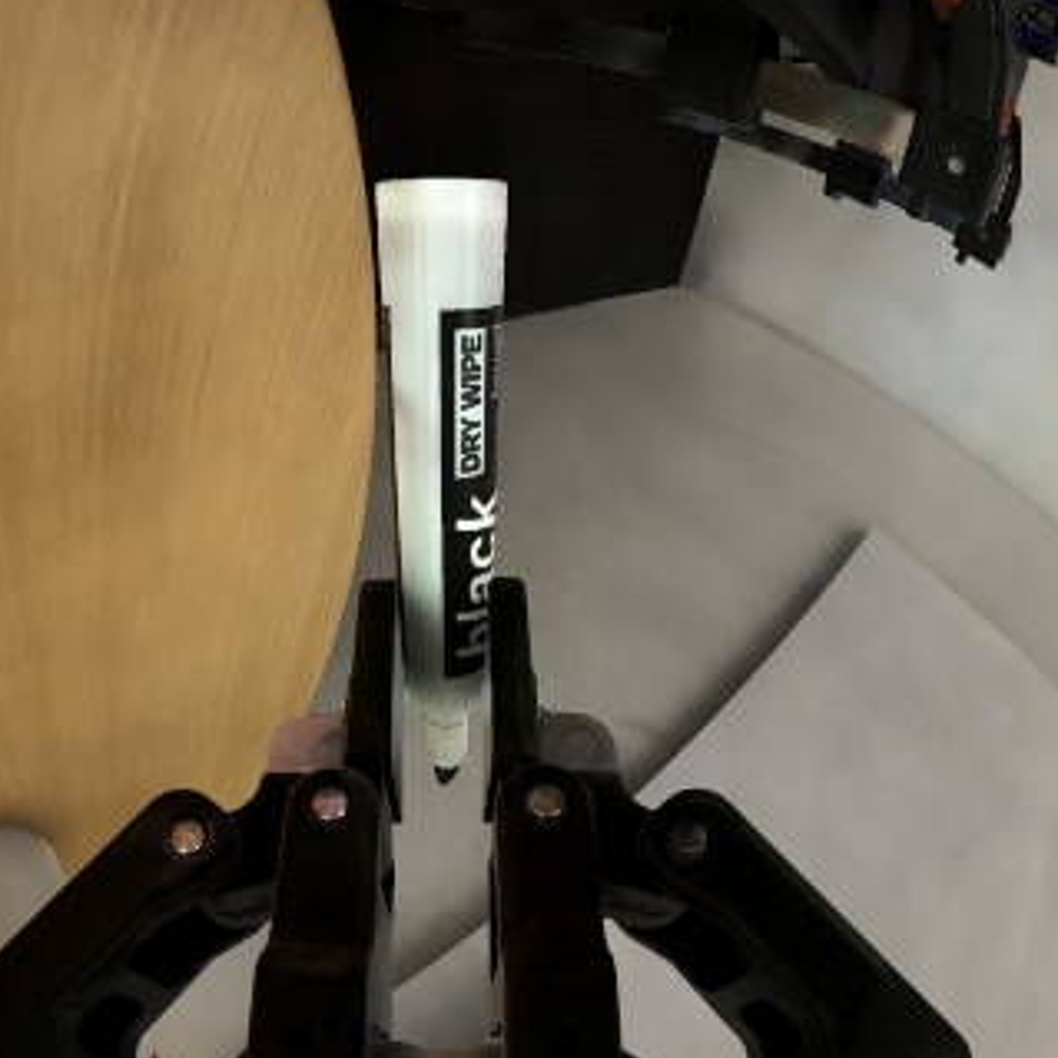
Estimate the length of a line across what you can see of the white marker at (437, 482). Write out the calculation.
True size ≈ 1.6 cm
Endpoints: (392, 482), (497, 482)
Apparent size = 497 - 392 = 105 px
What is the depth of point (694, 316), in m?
1.424
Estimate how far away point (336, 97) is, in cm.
13.5
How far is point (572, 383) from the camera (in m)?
1.083
